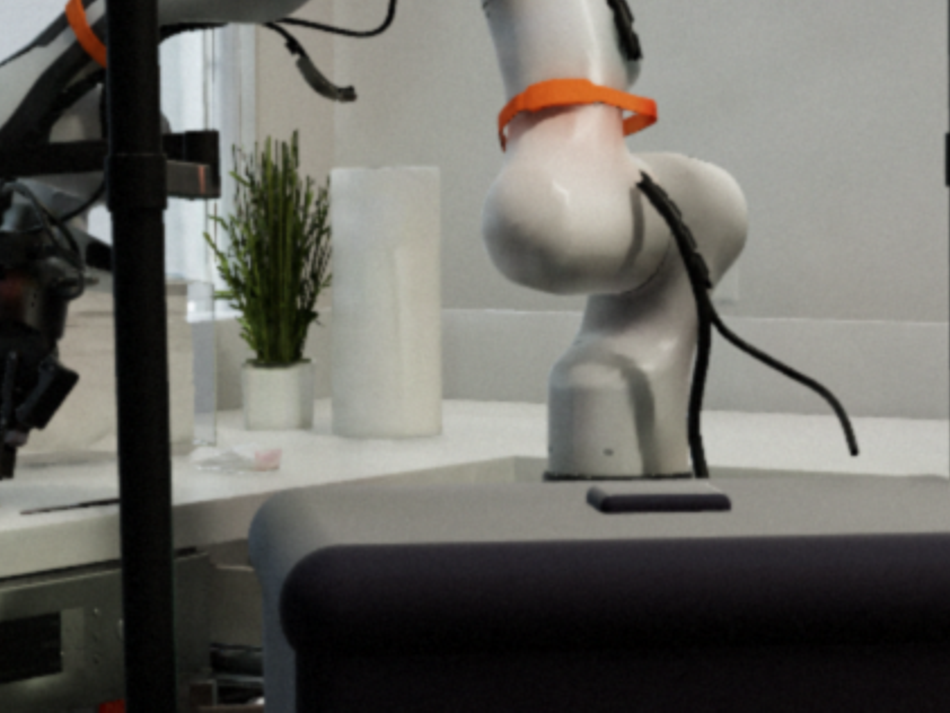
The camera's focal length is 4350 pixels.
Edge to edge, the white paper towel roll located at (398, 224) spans 0.11 meters.
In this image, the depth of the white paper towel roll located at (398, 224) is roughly 4.43 meters.
